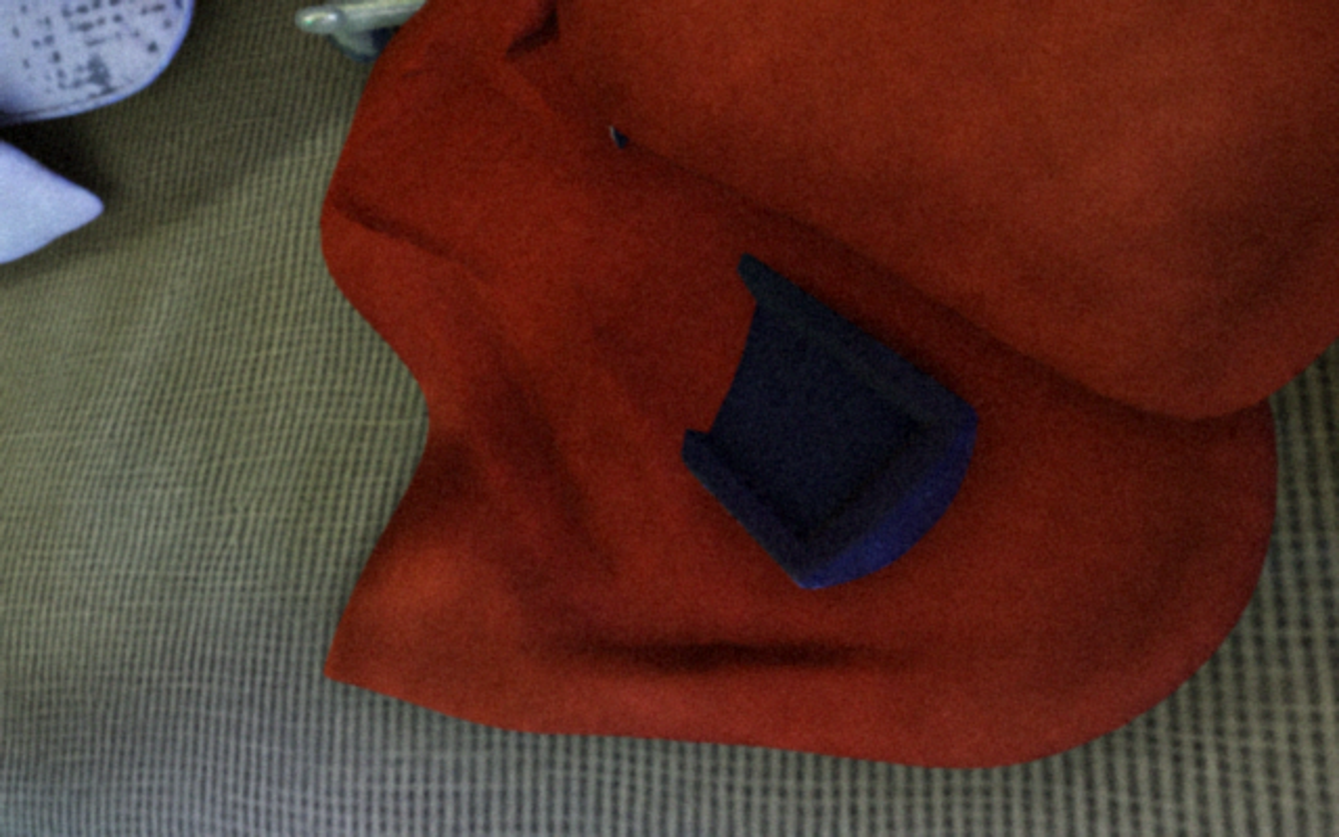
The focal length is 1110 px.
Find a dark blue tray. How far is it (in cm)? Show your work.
Pixel: (816, 419)
Opposite edges: (744, 528), (874, 338)
Apparent span = sqrt((874 - 744)^2 + (528 - 338)^2) = 230 px
Real span ≈ 5.7 cm
Depth = focal length * real span / apparent span = 1110 * 5.7 / 230 = 27.5 cm
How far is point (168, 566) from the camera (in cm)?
41.3
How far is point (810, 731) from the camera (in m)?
0.269
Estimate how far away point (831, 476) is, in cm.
26.7
